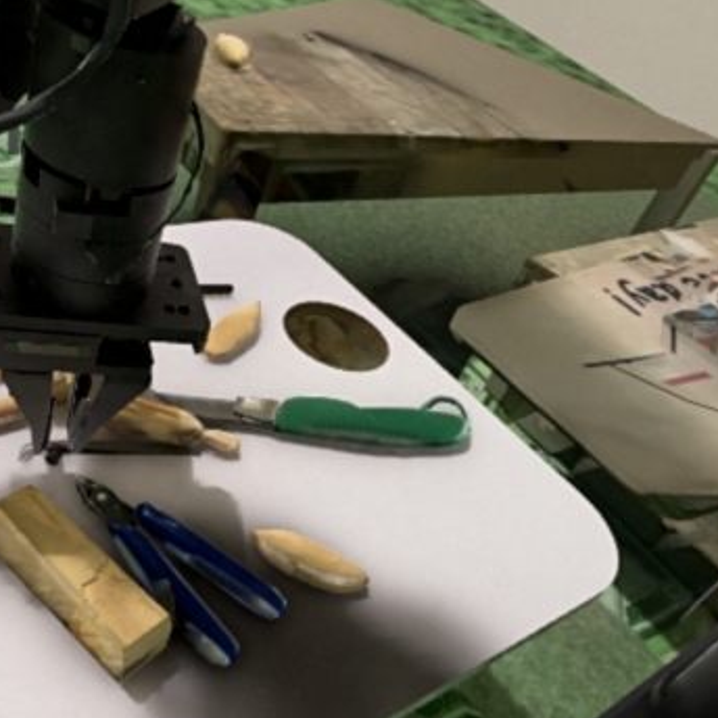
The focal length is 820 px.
Q1. What's the distance from my viewpoint to the green utility knife near (422, 433)? A rough figure will do.
A1. 20 inches

Q2. What depth would a depth sensor at the camera report for the blue handled cutting pliers near (195, 620)? A rough figure will do.
A2. 14 inches

Q3. Let me know the depth of the spot at (145, 40). A rough figure will do.
A3. 10 inches

Q4. Check if the wooden block near (36, 558) is closer to camera than the spot at (247, 174).
A4. yes

Q5. What's the spatial distance between the wooden block near (36, 558) and the pointed wooden carving near (339, 579)? A rough figure will do.
A5. 6 inches

Q6. Okay, how far behind the pointed wooden carving near (339, 579) does the spot at (272, 69) sit? A rough figure will do.
A6. 17 inches

